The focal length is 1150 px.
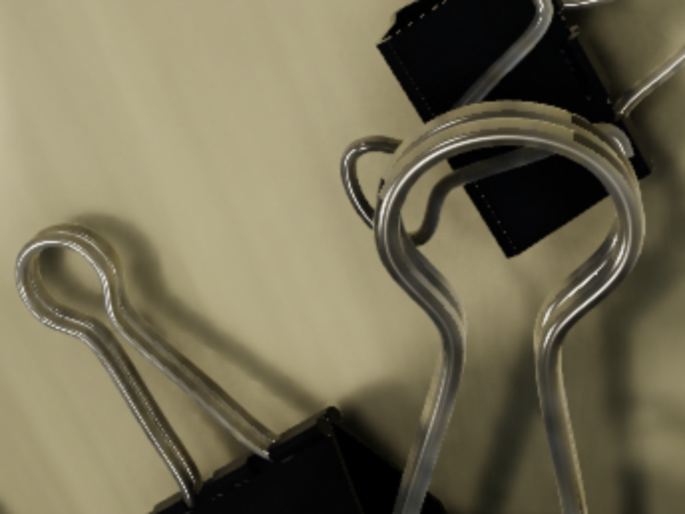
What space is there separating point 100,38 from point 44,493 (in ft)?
0.198

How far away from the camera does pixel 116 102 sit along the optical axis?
0.341ft

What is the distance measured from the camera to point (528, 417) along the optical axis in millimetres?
107

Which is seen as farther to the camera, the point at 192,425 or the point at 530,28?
the point at 192,425

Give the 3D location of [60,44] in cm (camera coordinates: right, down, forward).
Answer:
(-2.5, -1.9, 10.3)

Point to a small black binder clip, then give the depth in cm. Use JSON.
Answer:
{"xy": [476, 20], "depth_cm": 8.1}

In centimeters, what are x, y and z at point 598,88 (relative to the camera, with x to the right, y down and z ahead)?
(1.9, -1.2, 8.2)

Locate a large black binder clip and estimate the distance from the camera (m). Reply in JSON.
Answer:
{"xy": [407, 160], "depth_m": 0.077}

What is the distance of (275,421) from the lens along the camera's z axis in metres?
0.118

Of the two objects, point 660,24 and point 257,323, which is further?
point 257,323

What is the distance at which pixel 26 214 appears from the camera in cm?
11.5

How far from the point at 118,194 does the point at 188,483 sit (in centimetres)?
3.1

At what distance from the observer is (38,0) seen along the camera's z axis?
0.101 meters

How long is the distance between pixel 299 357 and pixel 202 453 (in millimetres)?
20

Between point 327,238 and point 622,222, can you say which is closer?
point 622,222

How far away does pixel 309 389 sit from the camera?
0.114 meters

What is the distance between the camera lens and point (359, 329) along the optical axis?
4.26 inches

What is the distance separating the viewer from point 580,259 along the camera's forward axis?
0.096 metres
